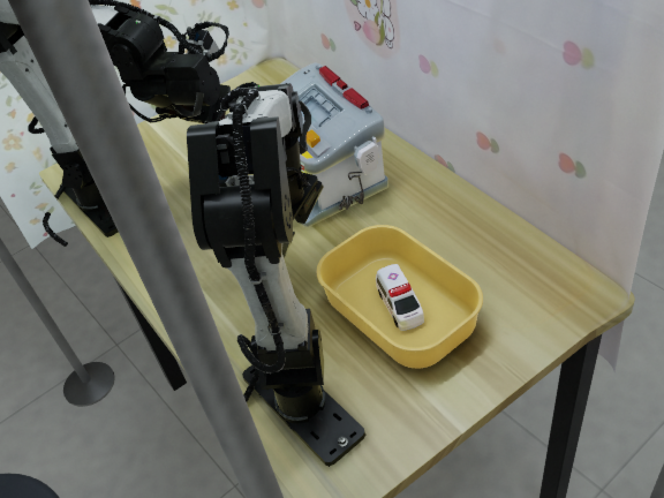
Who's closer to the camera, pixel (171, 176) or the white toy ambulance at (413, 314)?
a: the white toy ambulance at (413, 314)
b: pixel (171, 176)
a
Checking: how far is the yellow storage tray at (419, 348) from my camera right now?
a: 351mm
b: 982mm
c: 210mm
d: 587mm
b
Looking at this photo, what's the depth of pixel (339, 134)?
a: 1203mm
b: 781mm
a
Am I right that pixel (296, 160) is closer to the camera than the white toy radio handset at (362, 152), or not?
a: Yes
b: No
a
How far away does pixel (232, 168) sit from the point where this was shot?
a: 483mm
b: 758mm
b
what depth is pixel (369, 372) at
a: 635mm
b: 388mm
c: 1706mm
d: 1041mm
d
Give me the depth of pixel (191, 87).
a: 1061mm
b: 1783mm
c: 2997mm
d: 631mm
a
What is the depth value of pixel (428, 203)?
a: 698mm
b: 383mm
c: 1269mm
c
